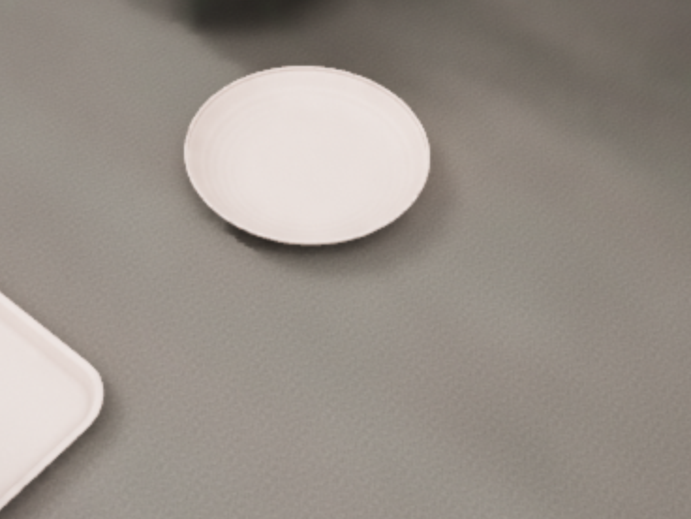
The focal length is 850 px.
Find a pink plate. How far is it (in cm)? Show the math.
Location: (329, 145)
Opposite edges: (184, 155), (429, 155)
Apparent size = 429 - 184 = 245 px
Real size ≈ 20.2 cm
Depth = focal length × real size / apparent size = 850 × 20.2 / 245 = 70.1 cm
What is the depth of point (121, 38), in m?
0.82
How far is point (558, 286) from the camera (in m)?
0.67
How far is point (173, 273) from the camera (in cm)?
65.2
